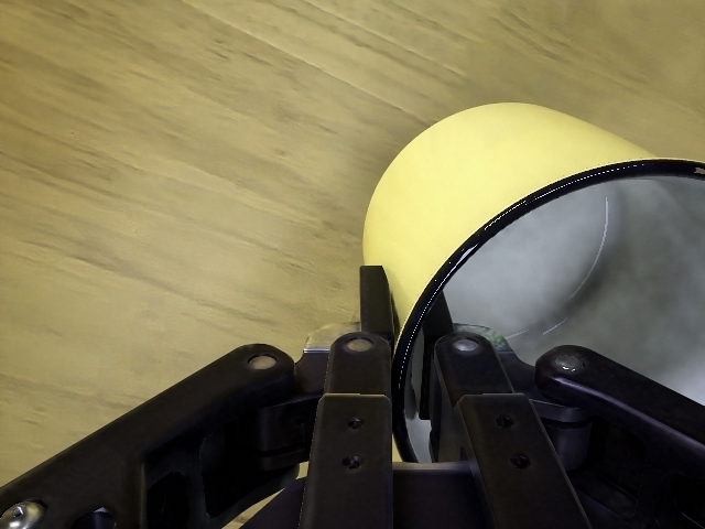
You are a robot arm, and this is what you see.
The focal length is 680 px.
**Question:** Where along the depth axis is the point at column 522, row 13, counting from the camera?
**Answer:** Around 10 in.

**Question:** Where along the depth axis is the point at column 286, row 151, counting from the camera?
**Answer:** Around 10 in.

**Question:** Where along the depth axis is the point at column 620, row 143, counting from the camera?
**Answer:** Around 6 in.

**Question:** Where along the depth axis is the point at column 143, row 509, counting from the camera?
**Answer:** Around 4 in.

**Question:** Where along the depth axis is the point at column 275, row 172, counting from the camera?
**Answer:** Around 10 in.

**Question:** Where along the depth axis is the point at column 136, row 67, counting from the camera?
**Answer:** Around 9 in.

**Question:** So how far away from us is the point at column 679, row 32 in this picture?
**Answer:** It's 10 in away.

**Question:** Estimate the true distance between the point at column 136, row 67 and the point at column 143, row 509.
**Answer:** Best guess: 7 in.

